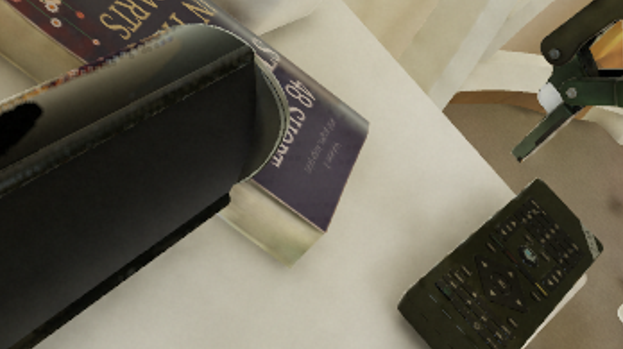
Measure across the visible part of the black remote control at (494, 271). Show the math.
Actual size ≈ 5.4 cm
Edges: (465, 238), (540, 323)
Size in pixels = √((540 − 465)² + (323 − 238)²) = 113 px
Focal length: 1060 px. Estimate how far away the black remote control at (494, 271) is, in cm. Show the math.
Distance from the camera = focal length × actual size / size in pixels = 1060 × 5.4 / 113 = 50.7 cm
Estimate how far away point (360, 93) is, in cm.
59.9
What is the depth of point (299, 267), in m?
0.475
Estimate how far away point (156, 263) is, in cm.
42.8
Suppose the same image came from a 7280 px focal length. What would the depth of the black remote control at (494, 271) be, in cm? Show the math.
Distance from the camera = focal length × actual size / size in pixels = 7280 × 5.4 / 113 = 347.9 cm
